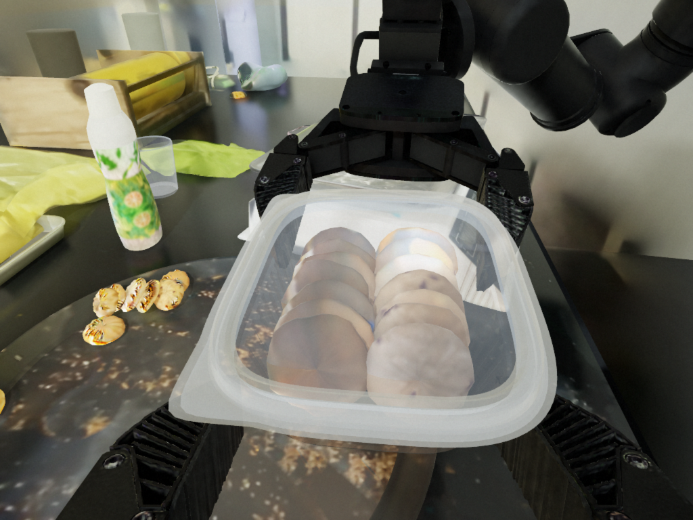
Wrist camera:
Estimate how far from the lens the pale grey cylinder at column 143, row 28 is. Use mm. 1350 mm or so.
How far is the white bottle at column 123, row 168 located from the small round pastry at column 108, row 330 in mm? ~202 mm
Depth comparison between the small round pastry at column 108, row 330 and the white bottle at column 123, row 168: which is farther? The white bottle, it's more distant.
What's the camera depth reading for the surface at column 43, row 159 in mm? It's 848 mm away.
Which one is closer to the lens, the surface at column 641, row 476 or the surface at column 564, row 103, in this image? The surface at column 641, row 476 is in front.
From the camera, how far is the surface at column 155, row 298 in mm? I'd estimate 471 mm.
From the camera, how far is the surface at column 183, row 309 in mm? 476 mm.
